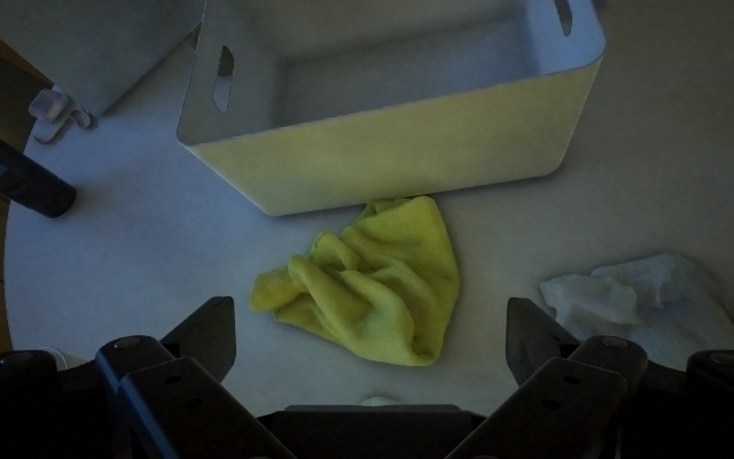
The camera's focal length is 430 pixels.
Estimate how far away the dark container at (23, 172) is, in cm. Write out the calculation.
Real span ≈ 6.1 cm
Edges: (8, 197), (32, 159)
Span in pixels = sqrt((32 - 8)^2 + (197 - 159)^2) = 45 px
Depth = focal length * real span / span in pixels = 430 * 6.1 / 45 = 58.3 cm
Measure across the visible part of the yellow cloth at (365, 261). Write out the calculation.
Real span ≈ 16.9 cm
Edges: (338, 344), (386, 198)
Span in pixels = sqrt((386 - 338)^2 + (344 - 198)^2) = 154 px
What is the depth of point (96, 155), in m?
0.684
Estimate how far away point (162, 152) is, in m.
0.645
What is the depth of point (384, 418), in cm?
6.7
